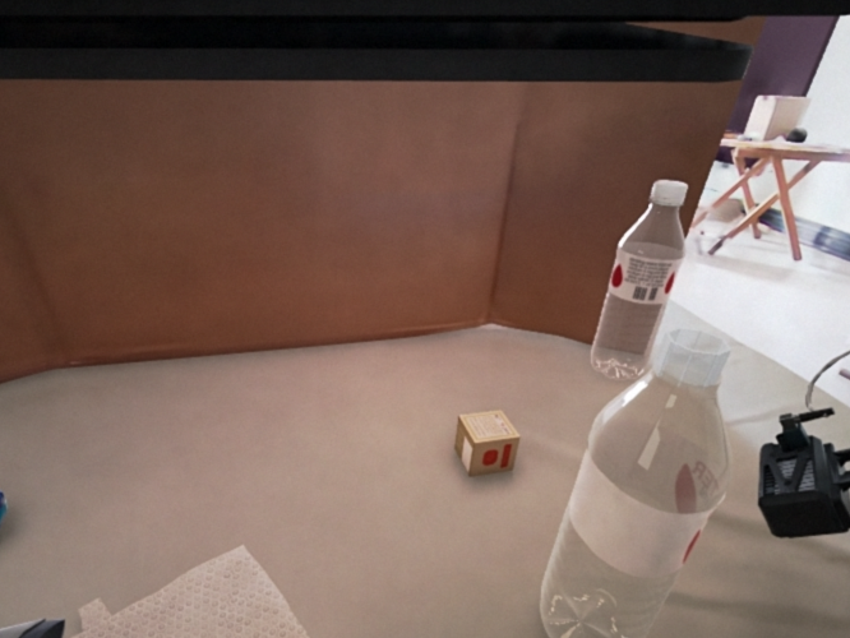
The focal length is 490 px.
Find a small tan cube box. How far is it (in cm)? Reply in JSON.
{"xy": [476, 434], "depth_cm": 44.4}
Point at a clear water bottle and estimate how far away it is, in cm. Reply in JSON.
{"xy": [647, 537], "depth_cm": 23.4}
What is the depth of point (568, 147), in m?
0.577
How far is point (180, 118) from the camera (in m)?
0.487
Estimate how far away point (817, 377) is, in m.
0.308
